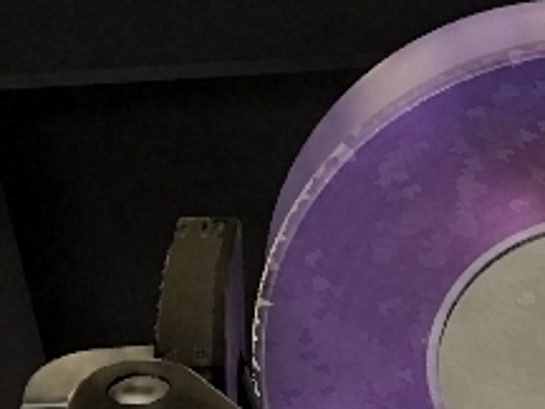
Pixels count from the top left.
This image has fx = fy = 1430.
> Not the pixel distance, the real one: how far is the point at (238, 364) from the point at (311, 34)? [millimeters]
69 millimeters.
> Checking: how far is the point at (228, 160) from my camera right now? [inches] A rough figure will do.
11 inches.
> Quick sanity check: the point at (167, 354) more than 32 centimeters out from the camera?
No.
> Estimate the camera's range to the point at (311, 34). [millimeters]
210 millimeters.
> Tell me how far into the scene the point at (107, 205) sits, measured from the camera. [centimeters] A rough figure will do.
27 centimeters.
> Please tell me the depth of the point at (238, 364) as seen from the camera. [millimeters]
155 millimeters.
